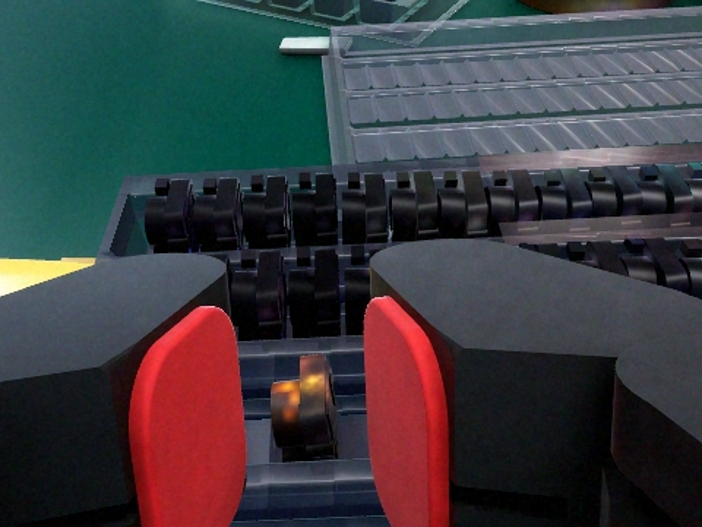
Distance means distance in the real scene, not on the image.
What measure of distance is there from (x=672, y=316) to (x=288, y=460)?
0.332 feet

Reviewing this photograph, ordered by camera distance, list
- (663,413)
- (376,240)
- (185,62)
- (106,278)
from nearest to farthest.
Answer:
(663,413), (106,278), (376,240), (185,62)

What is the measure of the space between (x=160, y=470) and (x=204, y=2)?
0.49 m

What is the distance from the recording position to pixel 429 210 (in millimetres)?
208

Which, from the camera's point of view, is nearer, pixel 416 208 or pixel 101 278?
pixel 101 278

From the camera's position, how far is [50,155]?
1.226 feet

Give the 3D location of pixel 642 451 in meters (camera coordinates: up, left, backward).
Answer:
(-0.017, -0.026, -0.066)

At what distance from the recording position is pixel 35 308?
0.333ft

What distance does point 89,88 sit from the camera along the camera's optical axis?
42.8 centimetres

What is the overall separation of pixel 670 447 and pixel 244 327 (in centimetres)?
14.5

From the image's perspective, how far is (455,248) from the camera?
0.12 meters

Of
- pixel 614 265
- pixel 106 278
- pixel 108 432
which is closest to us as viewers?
pixel 108 432

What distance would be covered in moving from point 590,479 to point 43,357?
63mm

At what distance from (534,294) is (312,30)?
0.42 meters

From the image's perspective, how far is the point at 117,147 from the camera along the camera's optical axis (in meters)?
0.38

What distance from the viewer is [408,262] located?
4.51 inches

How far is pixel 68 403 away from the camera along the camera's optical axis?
3.19 inches

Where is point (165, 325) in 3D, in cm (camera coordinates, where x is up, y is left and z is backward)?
(-0.8, 2.4, -9.5)

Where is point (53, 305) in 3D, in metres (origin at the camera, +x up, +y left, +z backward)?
(-0.006, 0.041, -0.102)

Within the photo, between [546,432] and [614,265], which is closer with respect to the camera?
[546,432]

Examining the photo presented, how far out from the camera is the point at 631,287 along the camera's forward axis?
3.88 inches

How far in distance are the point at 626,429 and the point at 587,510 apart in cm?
2.0
